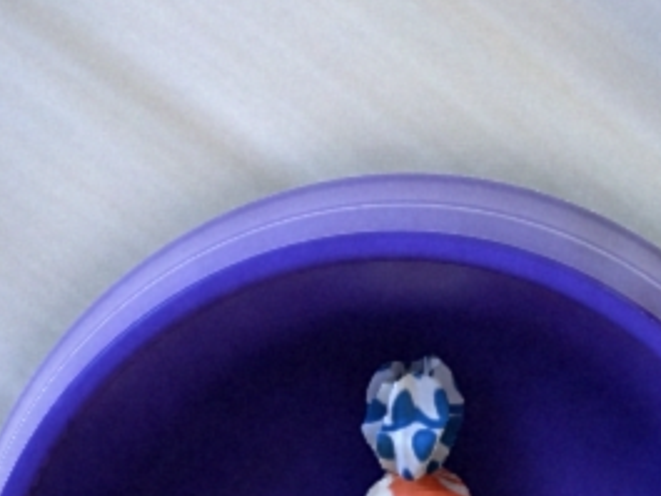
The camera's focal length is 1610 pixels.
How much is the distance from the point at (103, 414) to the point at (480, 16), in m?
Roughly 0.08 metres
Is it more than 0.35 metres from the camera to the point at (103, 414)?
No
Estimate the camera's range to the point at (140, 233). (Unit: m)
Roughly 0.23 metres
